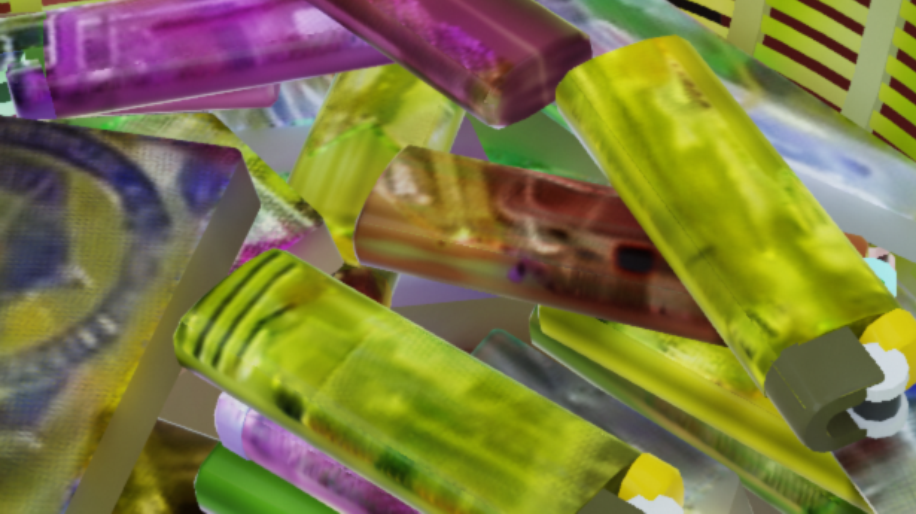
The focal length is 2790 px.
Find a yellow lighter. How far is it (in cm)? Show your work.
Position in the image: (353, 395)
Edge pixels: (389, 492), (467, 353)
Size in pixels = sqrt((467 - 389)^2 + (492 - 353)^2) = 159 px
Actual size ≈ 2.1 cm
Depth = focal length * actual size / size in pixels = 2790 * 2.1 / 159 = 36.8 cm
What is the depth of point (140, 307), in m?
0.38
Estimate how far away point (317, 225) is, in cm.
39.9
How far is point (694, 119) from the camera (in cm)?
38.9
